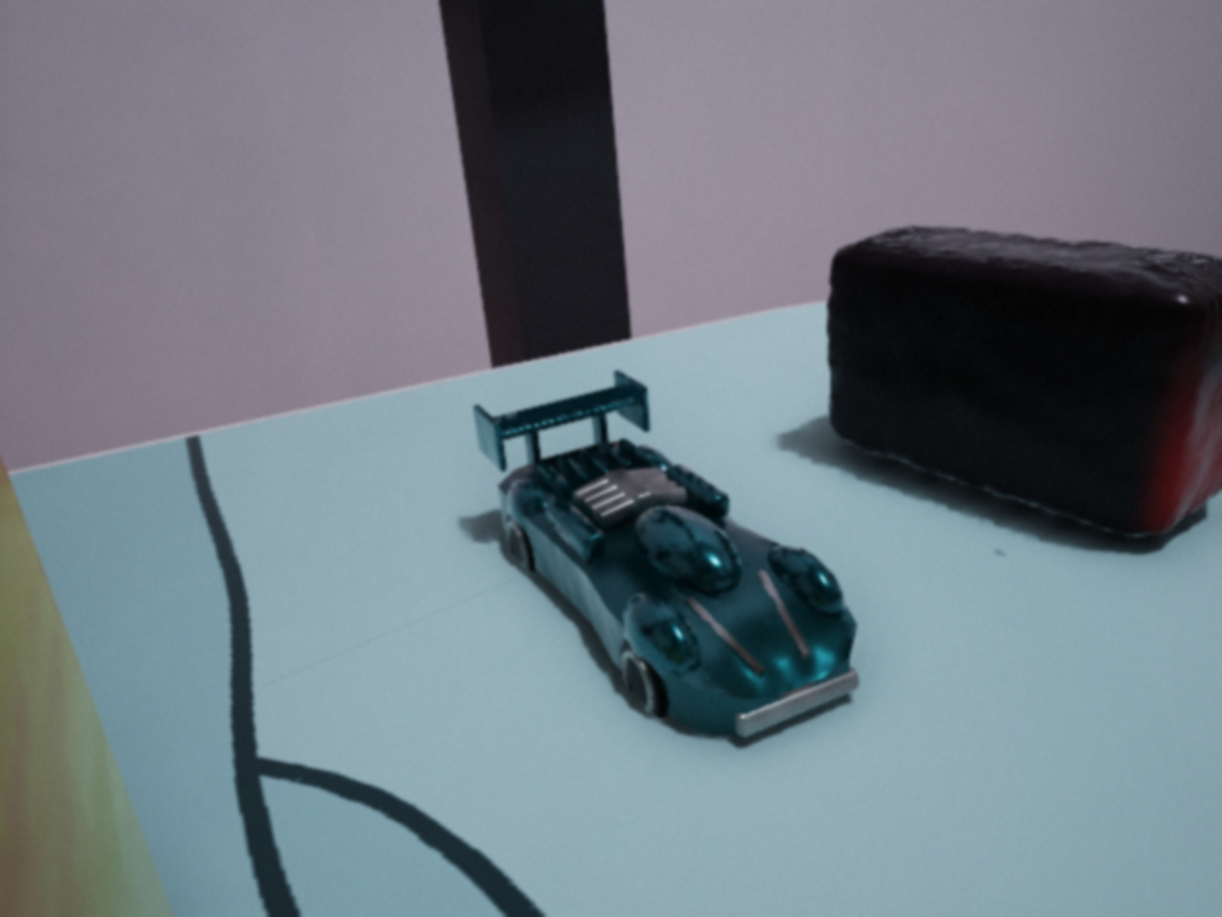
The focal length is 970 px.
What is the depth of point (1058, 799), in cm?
10.2
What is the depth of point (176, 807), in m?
0.11
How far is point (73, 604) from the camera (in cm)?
15.8
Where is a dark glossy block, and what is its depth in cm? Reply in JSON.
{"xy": [1033, 331], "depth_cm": 14.5}
